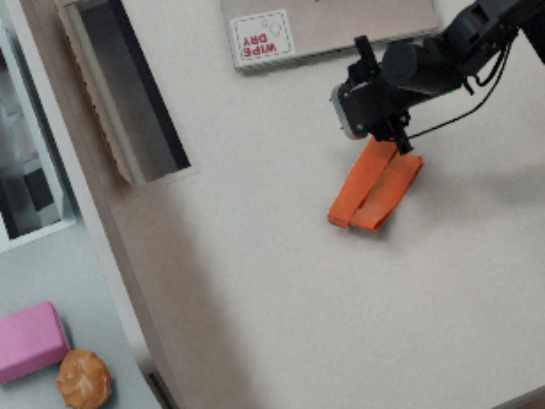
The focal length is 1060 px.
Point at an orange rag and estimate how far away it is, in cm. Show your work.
Position in the image: (365, 190)
Endpoints: (348, 174), (397, 203)
Size in pixels = sqrt((397 - 348)^2 + (203 - 174)^2) = 57 px
True size: about 8.3 cm
Depth = focal length * true size / size in pixels = 1060 * 8.3 / 57 = 154.4 cm
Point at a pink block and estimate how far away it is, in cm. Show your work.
Position in the image: (25, 340)
Endpoints: (11, 315), (33, 371)
Size in pixels = sqrt((33 - 11)^2 + (371 - 315)^2) = 60 px
True size: about 8.2 cm
Depth = focal length * true size / size in pixels = 1060 * 8.2 / 60 = 144.9 cm
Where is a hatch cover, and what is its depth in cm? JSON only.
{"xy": [114, 121], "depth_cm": 162.4}
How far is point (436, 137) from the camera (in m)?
1.583
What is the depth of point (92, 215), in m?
1.162
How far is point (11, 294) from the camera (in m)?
1.503
